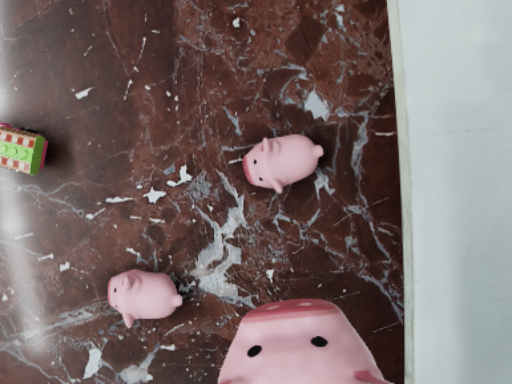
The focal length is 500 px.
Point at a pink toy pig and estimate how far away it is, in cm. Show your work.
Location: (273, 154)
Edges: (248, 179), (312, 141)
Size in the image = √((312 − 248)² + (179 − 141)²) = 74 px
Real size ≈ 4.7 cm
Distance = focal length × real size / size in the image = 500 × 4.7 / 74 = 31.8 cm
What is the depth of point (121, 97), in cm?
31.2
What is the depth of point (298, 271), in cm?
33.6
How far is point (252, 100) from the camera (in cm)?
32.7
